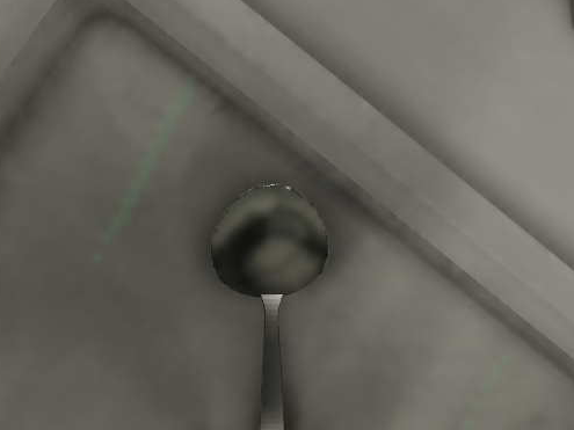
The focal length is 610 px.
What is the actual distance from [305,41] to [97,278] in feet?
0.367

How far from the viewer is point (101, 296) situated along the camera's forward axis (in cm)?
21.5

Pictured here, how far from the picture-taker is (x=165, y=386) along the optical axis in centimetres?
21.8

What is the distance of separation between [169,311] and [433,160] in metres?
0.104

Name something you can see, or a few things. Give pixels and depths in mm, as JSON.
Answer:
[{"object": "steel spoon", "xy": [258, 242], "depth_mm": 204}]

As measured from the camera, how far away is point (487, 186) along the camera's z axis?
0.221 metres

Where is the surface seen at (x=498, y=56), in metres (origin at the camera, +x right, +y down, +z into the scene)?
(0.075, -0.057, 0.218)

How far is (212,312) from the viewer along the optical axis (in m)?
0.216

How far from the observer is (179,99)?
0.210 meters

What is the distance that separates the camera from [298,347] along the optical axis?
0.218 metres

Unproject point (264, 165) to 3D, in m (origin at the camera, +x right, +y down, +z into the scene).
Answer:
(-0.008, -0.017, 0.213)

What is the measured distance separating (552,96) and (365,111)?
7.8cm

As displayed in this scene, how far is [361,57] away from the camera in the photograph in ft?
0.712

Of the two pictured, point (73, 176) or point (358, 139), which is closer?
point (358, 139)

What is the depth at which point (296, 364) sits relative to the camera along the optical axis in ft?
0.716

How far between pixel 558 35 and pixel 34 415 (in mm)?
231

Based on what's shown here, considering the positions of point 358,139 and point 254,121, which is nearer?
point 358,139
